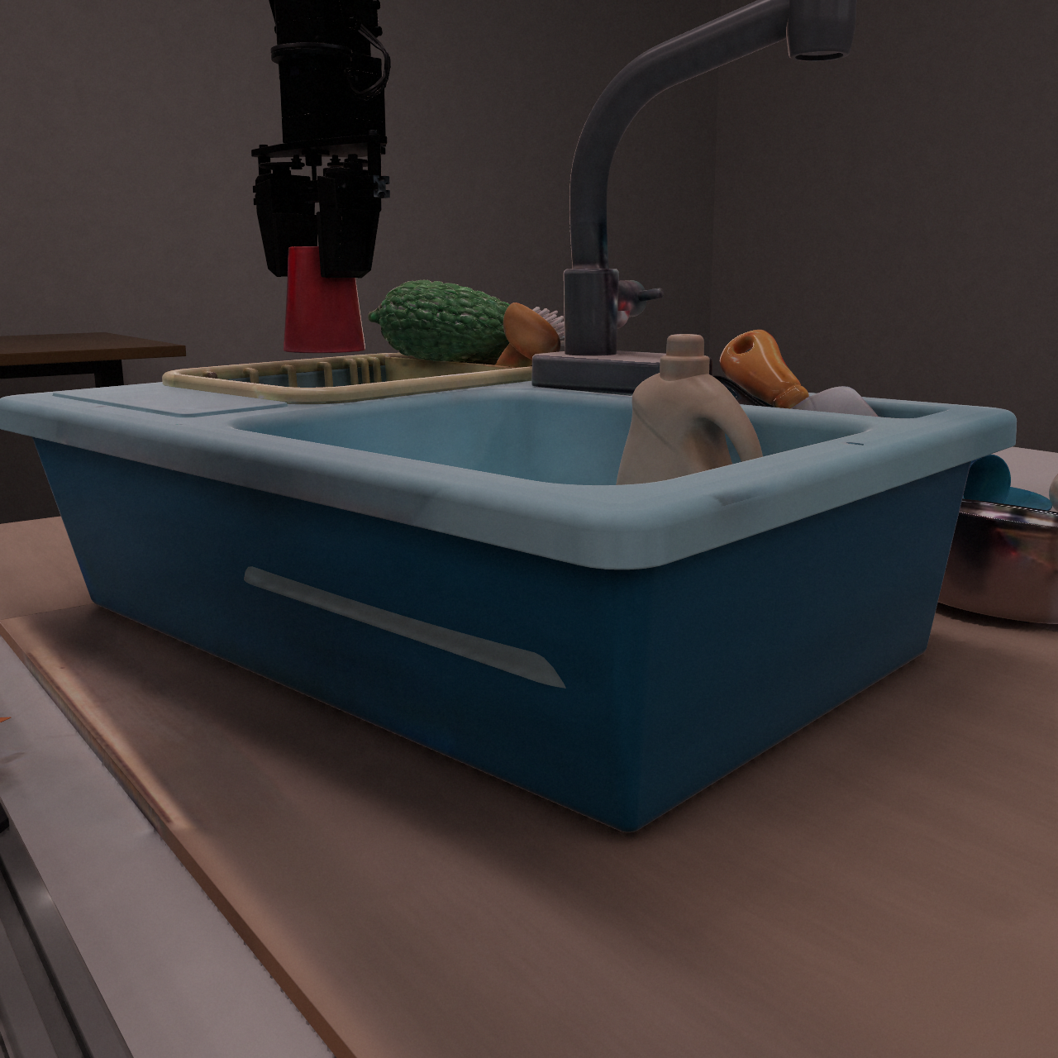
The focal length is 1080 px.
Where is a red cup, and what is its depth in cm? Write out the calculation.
Position in the image: (336, 311)
Edges: (285, 299), (358, 299)
Size in the image = 358 - 285 = 73 px
Physical size ≈ 3.7 cm
Depth = focal length · physical size / size in the image = 1080 · 3.7 / 73 = 54.7 cm
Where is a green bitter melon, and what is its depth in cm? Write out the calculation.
Position in the image: (466, 329)
Edges: (437, 361), (440, 282)
Size in the image = √((440 - 437)² + (361 - 282)²) = 79 px
Physical size ≈ 4.5 cm
Depth = focal length · physical size / size in the image = 1080 · 4.5 / 79 = 61.5 cm
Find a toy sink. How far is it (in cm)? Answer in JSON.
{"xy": [463, 540], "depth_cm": 32.4}
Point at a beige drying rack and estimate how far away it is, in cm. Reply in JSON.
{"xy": [402, 378], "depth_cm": 65.5}
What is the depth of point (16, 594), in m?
0.58
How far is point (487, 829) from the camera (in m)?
0.34
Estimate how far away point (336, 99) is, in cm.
53.6
